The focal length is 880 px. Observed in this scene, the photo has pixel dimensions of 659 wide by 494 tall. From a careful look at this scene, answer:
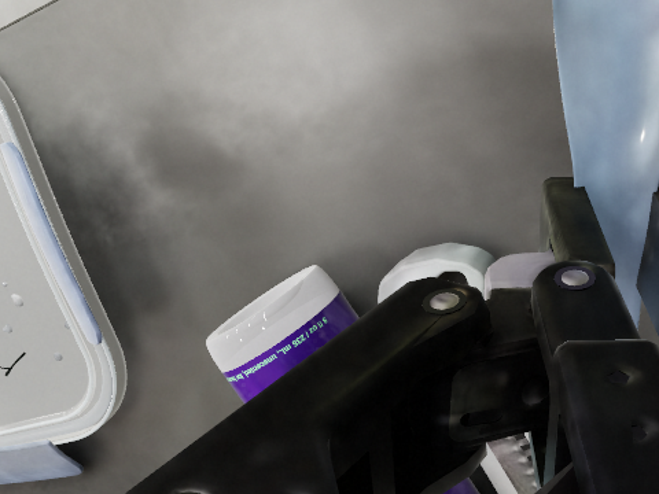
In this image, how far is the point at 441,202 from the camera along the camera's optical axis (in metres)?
0.28

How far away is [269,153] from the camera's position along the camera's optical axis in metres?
0.30

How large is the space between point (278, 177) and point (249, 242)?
29 millimetres

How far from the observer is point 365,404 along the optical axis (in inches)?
3.94

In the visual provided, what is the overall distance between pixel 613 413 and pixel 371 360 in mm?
31

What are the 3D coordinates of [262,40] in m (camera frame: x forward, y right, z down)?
(0.287, -0.021, -0.066)

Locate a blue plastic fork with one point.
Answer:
(636, 83)

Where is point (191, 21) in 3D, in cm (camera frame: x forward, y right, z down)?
(29.5, -4.5, -7.4)

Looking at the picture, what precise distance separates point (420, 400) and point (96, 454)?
305 millimetres

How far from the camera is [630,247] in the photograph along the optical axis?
0.16m

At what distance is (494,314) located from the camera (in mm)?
123

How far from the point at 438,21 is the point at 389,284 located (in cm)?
8.3

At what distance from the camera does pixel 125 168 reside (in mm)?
329

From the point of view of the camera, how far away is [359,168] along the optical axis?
0.29 metres

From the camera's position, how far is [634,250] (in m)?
0.16
